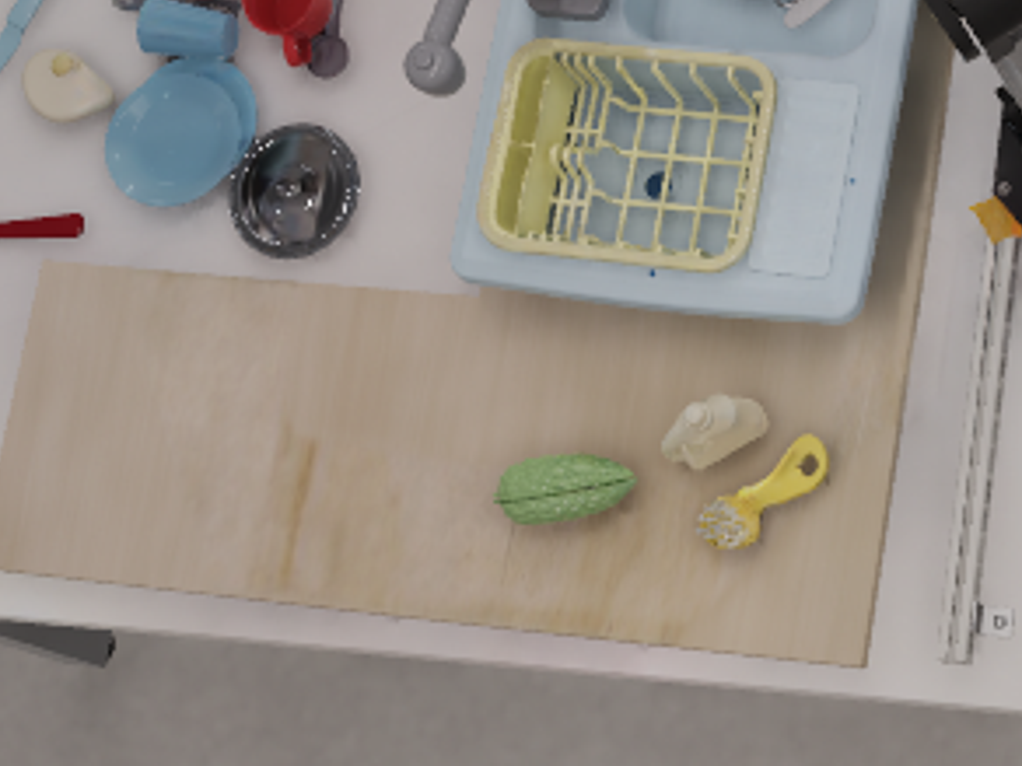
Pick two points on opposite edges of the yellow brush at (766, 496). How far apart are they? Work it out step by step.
Physical span ≈ 9.3 cm
Opposite edges: (707, 541), (825, 453)
Span in pixels = √((825 − 707)² + (541 − 453)²) = 147 px
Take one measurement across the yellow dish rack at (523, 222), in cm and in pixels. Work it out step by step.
Physical span ≈ 14.2 cm
Opposite edges: (615, 262), (638, 45)
Span in pixels = √((638 − 615)² + (262 − 45)²) = 218 px
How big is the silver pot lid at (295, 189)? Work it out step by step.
Physical span ≈ 9.6 cm
Opposite edges: (255, 250), (334, 133)
Span in pixels = √((334 − 255)² + (250 − 133)²) = 141 px
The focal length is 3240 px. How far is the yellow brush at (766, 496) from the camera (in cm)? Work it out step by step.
Distance from the camera = focal length × physical span ÷ span in pixels = 3240 × 9.3 ÷ 147 = 205.0 cm
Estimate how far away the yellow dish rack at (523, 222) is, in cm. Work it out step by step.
Distance from the camera = focal length × physical span ÷ span in pixels = 3240 × 14.2 ÷ 218 = 211.0 cm
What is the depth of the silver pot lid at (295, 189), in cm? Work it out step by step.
Distance from the camera = focal length × physical span ÷ span in pixels = 3240 × 9.6 ÷ 141 = 220.6 cm
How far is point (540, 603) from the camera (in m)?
2.087
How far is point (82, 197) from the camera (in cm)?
227.1
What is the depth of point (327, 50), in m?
2.246
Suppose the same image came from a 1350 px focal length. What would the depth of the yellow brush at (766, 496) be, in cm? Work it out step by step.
Distance from the camera = focal length × physical span ÷ span in pixels = 1350 × 9.3 ÷ 147 = 85.4 cm
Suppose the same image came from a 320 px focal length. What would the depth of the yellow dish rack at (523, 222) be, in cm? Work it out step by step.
Distance from the camera = focal length × physical span ÷ span in pixels = 320 × 14.2 ÷ 218 = 20.8 cm
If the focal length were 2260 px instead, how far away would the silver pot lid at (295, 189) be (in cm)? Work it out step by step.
Distance from the camera = focal length × physical span ÷ span in pixels = 2260 × 9.6 ÷ 141 = 153.9 cm
